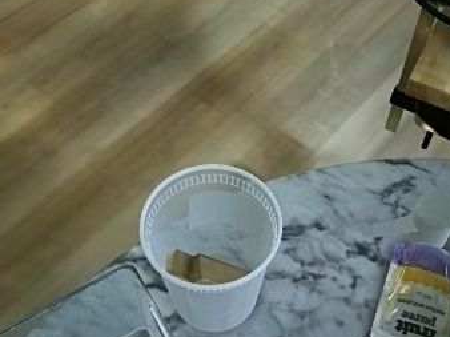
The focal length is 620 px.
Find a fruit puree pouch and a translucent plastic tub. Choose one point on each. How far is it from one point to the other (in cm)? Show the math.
Fruit puree pouch: at (421, 279), depth ≈ 60.9 cm
Translucent plastic tub: at (237, 208), depth ≈ 57.9 cm
Gap in the image plane ≈ 19.3 cm
Depth gap = 60.9 - 57.9 = 3.0 cm
Straight-line distance = sqrt(gap in the image plane^2 + depth gap^2) = sqrt(19.3^2 + 3.0^2) = 19.5 cm
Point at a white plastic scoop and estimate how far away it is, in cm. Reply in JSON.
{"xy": [430, 211], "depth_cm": 63.0}
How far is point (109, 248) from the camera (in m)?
1.465
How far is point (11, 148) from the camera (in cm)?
162.8
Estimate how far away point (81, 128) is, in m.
1.677
